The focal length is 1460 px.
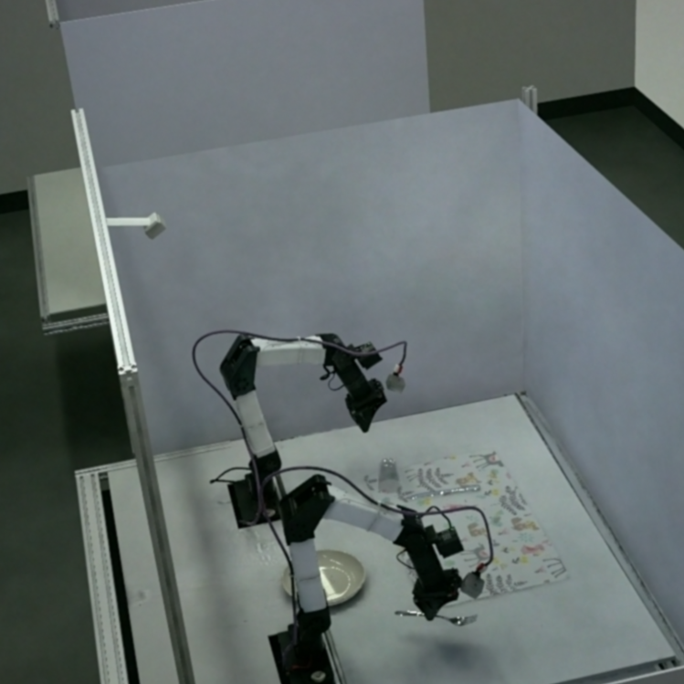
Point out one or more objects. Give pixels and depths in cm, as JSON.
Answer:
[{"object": "clear drinking glass", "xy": [389, 478], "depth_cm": 371.7}]

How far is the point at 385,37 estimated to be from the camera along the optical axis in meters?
4.48

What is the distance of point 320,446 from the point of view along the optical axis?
12.956ft

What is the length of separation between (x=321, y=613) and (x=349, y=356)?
0.73 metres

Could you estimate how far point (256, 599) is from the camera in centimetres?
342.9

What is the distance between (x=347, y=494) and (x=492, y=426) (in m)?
1.00

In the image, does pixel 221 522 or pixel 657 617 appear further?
pixel 221 522

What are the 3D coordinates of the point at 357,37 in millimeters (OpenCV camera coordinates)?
(47, -926, 4457)

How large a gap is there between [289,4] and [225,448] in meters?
1.36

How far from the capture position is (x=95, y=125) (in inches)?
173.50

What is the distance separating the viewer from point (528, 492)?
369.3 cm

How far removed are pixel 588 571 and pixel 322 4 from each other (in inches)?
75.98

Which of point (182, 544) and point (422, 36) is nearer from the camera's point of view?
point (182, 544)

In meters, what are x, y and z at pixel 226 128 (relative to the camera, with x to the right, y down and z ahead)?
(-0.354, -0.658, 4.505)

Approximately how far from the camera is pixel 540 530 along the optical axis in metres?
3.56

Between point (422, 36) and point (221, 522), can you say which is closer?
point (221, 522)

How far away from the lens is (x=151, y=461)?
2506 mm

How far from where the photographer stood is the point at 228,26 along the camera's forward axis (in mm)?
4351
